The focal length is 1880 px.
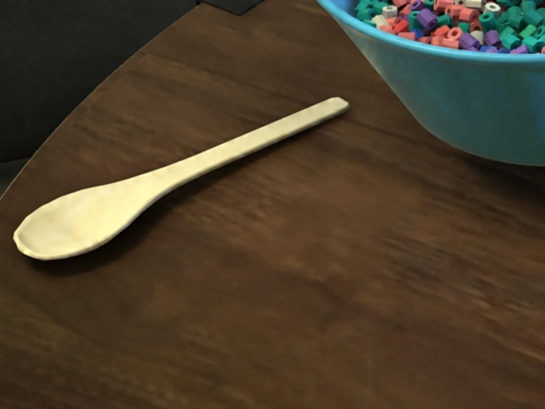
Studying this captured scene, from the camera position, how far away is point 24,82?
66.21 inches

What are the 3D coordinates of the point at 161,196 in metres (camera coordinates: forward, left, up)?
(0.694, 0.041, 0.003)

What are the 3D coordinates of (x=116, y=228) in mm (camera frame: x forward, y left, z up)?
(677, 56, -9)

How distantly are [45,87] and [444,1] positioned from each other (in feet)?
3.51

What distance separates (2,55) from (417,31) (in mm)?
1066

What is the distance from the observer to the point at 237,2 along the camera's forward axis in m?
0.81

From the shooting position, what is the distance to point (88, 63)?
1679 mm

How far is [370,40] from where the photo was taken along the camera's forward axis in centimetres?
61.2

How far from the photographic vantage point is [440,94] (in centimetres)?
61.7

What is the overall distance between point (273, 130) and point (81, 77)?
3.217 ft

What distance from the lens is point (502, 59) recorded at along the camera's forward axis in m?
0.58

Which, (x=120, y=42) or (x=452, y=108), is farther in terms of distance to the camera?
(x=120, y=42)

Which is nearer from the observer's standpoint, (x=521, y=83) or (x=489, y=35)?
(x=521, y=83)

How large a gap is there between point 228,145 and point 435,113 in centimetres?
10.9

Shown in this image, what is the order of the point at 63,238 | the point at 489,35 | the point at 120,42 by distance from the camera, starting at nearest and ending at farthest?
1. the point at 489,35
2. the point at 63,238
3. the point at 120,42

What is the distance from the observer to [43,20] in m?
1.65

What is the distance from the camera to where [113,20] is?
166.1 centimetres
